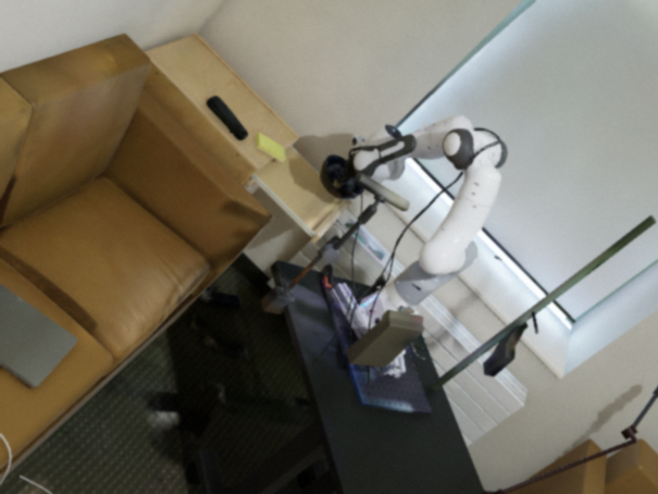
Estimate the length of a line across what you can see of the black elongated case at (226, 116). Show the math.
Actual size ≈ 18.1 cm
Edge pixels: (210, 97), (245, 138)
Size in pixels = √((245 - 210)² + (138 - 97)²) = 54 px
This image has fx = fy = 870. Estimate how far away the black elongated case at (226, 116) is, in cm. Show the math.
Depth = focal length · actual size / size in pixels = 870 · 18.1 / 54 = 291.6 cm
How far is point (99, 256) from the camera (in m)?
2.545
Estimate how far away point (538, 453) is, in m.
3.703
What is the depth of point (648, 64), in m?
3.352
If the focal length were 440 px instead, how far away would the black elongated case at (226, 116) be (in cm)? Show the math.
Depth = focal length · actual size / size in pixels = 440 · 18.1 / 54 = 147.5 cm
